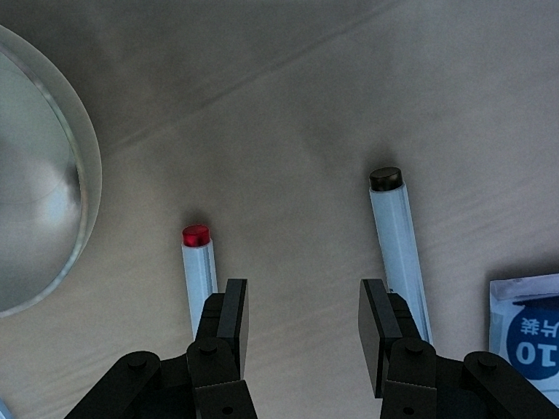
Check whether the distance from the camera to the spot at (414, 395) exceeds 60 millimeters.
yes
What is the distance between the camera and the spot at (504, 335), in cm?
Close to 25.3 centimeters.
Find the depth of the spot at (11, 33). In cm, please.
I'd say 19.1 centimeters.
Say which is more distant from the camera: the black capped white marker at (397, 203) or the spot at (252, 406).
The more distant is the black capped white marker at (397, 203).
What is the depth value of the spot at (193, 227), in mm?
Roughly 254 millimeters from the viewpoint.
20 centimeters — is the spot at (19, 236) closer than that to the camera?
no
